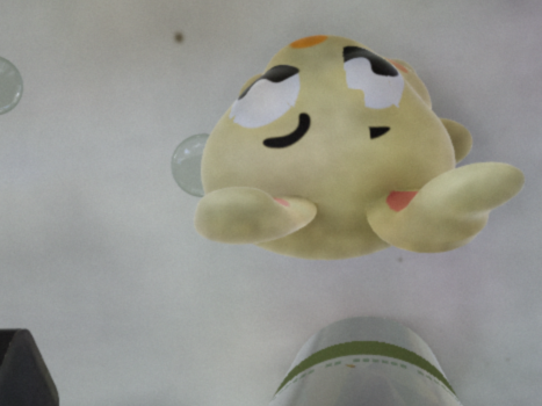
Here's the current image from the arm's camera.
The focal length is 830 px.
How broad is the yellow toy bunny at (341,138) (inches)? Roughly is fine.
About 2 in, judging by the image.

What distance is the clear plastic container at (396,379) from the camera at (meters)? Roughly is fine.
I'd say 0.22 m.

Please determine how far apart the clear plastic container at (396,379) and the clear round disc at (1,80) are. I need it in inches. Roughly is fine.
I'd say 6 in.

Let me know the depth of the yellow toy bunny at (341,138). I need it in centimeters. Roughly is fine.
That's 17 cm.

